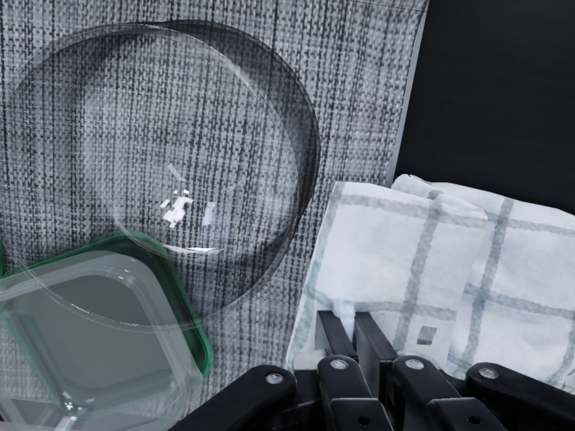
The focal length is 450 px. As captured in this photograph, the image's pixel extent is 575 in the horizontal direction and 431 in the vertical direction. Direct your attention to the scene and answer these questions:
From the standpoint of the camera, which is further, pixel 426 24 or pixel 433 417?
pixel 426 24

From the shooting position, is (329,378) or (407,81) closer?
(329,378)

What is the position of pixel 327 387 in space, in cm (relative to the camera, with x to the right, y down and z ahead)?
(1.0, 4.2, 10.9)

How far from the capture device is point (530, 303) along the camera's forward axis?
0.652 feet

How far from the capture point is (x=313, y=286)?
6.68 inches

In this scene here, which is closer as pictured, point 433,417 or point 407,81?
point 433,417

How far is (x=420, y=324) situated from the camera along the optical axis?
17.0 centimetres

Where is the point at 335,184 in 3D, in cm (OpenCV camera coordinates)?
(1.9, -1.2, 17.3)

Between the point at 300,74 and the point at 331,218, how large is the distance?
6.9cm

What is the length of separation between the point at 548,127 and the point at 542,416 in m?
0.15

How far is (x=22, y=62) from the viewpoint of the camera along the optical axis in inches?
7.71

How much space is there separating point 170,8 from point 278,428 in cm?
16.9

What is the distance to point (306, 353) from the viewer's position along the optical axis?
0.14m

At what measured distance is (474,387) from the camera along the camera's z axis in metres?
0.12

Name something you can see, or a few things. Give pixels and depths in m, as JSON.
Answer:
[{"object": "clear glass", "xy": [163, 151], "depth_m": 0.198}]

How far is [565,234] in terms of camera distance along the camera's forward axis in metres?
0.20

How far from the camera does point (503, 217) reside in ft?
0.68

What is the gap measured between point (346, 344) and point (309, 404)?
0.03 meters
